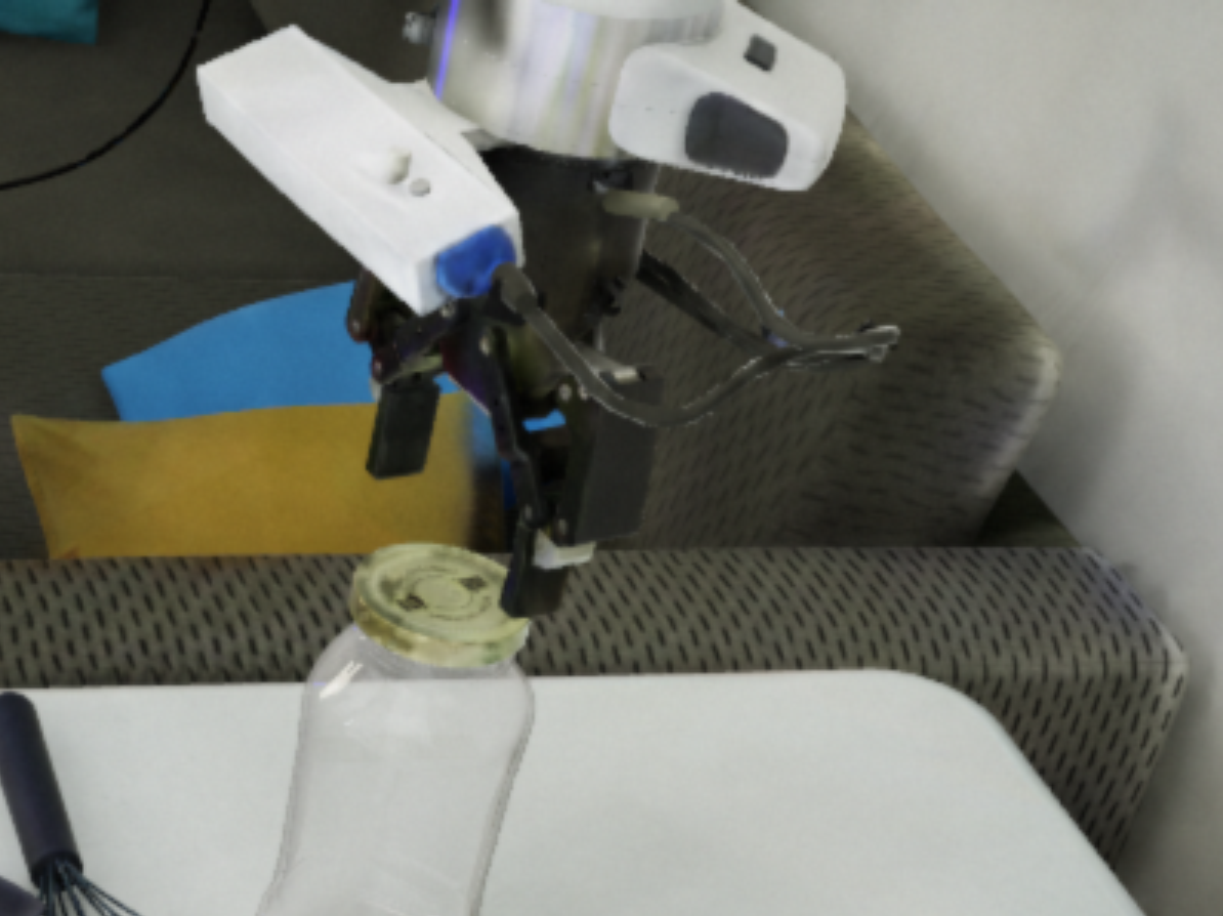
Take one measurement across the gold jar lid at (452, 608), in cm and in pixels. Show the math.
True size ≈ 6.4 cm
Opposite edges: (353, 583), (528, 627)
Size in the image = √((528 - 353)² + (627 - 583)²) = 180 px
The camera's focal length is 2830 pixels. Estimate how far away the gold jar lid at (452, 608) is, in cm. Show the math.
Distance from the camera = focal length · true size / size in the image = 2830 · 6.4 / 180 = 100.6 cm
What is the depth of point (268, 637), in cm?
139.0
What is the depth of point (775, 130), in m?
0.85
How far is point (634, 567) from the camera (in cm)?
148.8
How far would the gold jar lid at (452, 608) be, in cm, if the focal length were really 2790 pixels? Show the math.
Distance from the camera = focal length · true size / size in the image = 2790 · 6.4 / 180 = 99.2 cm
